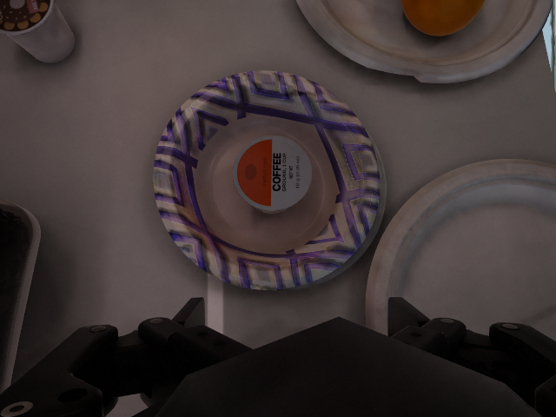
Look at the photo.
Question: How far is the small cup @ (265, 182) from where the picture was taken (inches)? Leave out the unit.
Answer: 9.1

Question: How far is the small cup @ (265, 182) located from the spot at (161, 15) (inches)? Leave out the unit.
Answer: 7.4

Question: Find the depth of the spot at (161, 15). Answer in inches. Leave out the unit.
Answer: 12.2

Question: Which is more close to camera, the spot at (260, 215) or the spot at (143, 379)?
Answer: spot at (143, 379)

